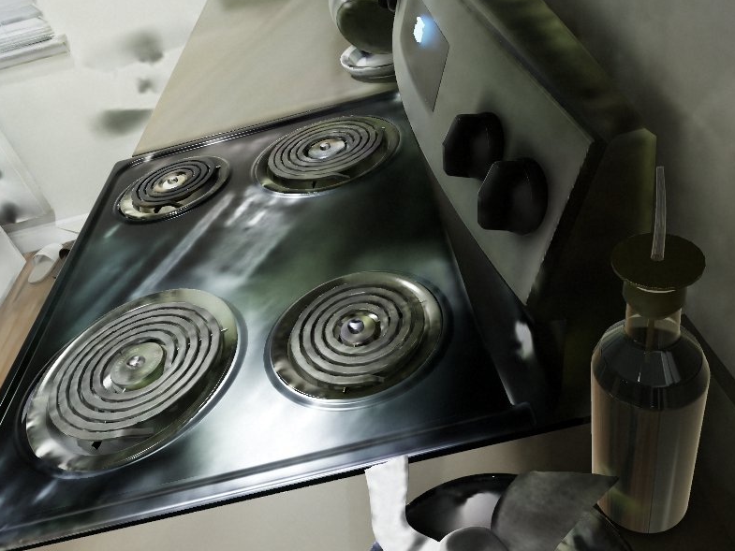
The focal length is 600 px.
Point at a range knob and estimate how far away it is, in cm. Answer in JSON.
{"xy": [481, 140], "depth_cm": 45.2}
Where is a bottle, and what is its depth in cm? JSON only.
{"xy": [654, 420], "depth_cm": 33.8}
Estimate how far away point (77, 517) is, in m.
0.520
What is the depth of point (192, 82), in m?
1.387
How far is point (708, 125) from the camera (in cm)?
33.4
